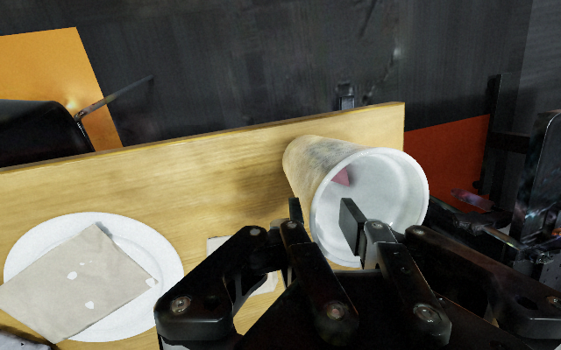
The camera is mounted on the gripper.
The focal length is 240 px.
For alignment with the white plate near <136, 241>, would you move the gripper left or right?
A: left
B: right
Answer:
A
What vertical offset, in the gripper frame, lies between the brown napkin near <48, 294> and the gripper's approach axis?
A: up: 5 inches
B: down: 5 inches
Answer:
B
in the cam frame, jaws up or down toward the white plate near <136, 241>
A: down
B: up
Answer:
A
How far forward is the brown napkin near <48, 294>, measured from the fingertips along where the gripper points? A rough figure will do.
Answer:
3 inches.
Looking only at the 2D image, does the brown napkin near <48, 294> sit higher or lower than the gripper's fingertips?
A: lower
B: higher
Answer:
A
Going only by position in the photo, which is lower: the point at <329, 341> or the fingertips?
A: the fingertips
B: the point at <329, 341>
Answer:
B
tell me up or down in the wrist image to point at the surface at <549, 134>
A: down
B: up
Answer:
B
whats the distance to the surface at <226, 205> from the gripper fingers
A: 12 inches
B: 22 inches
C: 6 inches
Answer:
C
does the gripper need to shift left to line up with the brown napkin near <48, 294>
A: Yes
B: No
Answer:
A
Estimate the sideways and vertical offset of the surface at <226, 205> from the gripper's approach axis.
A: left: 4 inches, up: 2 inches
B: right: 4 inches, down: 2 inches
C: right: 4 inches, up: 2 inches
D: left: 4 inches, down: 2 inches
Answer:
D
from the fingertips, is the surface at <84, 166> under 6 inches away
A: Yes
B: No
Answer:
B
